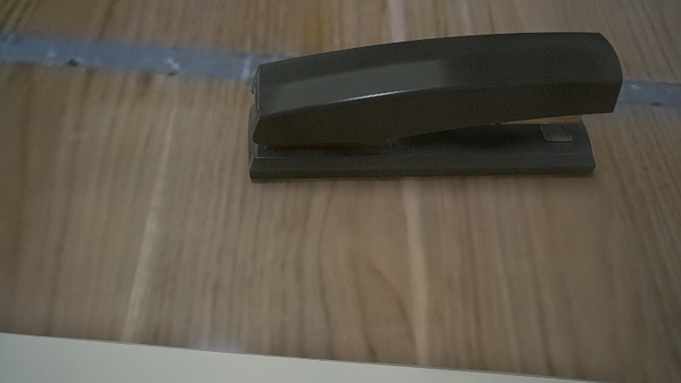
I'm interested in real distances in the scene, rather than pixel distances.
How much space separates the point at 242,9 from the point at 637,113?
211mm

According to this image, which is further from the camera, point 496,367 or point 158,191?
point 158,191

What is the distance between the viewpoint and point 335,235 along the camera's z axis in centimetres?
24.8

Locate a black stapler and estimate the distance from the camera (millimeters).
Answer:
[489, 133], 270 millimeters

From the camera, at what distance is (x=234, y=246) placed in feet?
0.79

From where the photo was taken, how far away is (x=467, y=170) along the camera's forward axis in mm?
266

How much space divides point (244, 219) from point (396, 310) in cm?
7.2

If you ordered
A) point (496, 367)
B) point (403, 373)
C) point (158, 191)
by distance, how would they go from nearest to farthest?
point (403, 373), point (496, 367), point (158, 191)

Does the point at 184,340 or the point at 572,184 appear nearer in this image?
the point at 184,340

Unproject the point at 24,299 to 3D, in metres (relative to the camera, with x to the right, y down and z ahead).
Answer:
(-0.116, 0.039, 0.221)

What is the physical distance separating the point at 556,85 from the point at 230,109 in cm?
14.4

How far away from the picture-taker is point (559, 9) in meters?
0.35

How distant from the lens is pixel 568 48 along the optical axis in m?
0.24

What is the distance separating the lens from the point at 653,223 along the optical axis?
265 millimetres

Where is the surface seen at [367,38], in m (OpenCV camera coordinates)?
(0.014, -0.081, 0.319)

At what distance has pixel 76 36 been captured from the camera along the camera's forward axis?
0.990ft

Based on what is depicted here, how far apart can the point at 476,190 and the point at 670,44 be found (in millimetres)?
164

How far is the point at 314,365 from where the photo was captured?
20.0 cm
